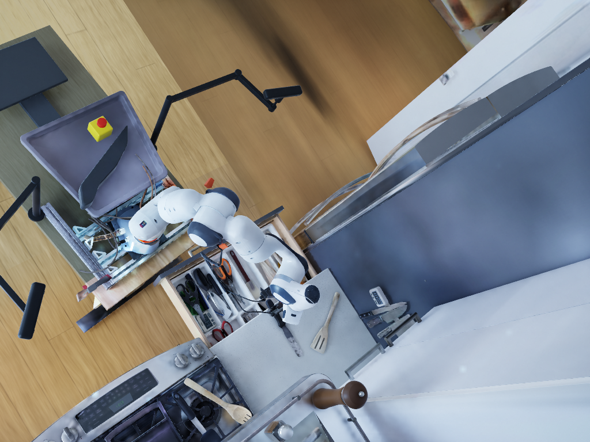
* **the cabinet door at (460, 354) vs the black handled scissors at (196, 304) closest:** The cabinet door.
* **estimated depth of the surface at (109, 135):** 2.27 m.
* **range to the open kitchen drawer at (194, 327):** 2.30 m.
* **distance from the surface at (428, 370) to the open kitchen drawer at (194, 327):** 1.16 m.
